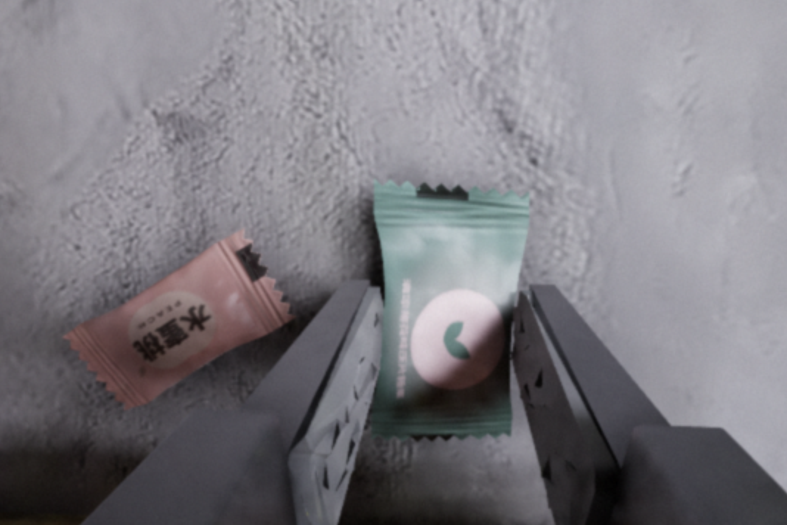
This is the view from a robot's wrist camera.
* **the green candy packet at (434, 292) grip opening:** 23 mm
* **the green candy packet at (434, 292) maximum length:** 48 mm
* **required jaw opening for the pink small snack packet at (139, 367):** 21 mm
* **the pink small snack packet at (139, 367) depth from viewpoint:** 87 mm
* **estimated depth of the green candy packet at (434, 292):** 68 mm
